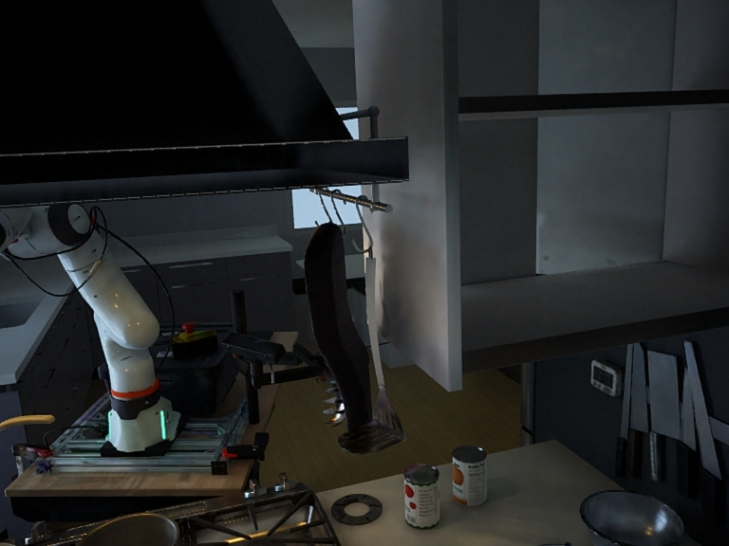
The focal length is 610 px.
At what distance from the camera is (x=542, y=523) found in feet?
4.240

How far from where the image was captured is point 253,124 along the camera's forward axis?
98.2cm

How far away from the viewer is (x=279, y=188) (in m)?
0.630

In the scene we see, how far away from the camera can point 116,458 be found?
1.605 meters

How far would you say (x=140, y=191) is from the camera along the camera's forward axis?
677mm

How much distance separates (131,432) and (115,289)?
38.9cm

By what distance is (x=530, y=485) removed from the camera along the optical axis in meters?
1.434

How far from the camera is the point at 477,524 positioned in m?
1.299

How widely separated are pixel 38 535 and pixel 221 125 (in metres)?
0.941

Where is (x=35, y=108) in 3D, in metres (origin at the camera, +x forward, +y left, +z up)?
(0.869, 0.466, 0.233)

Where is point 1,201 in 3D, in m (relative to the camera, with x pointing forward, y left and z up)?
(0.610, 0.361, 0.071)

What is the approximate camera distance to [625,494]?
4.132ft

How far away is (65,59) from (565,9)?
36.58 inches

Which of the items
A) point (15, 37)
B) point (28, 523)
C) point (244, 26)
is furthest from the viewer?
point (28, 523)

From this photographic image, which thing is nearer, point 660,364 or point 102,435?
point 660,364

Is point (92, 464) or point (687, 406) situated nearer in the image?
point (687, 406)

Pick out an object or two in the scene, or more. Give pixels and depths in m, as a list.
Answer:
- cleaver (661, 392): 1.246 m
- knife (688, 424): 1.187 m

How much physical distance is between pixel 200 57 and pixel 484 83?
1.485 ft
